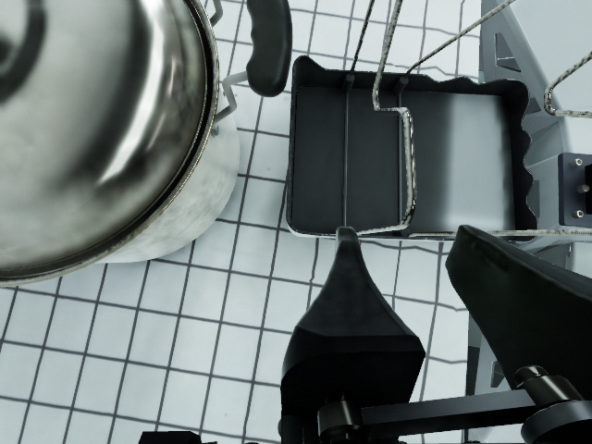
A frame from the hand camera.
[request] Depth check: is the dark grey rack located at (397, 140) in front of the silver pot located at (211, 160) from the camera's point of view?
[reply] No
[request] Of pixel (73, 79) and pixel (301, 131), which lies nearer to the camera?
[reply] Pixel (73, 79)
[request] Which is farther out, pixel (477, 189) or pixel (576, 124)?
[reply] Pixel (576, 124)
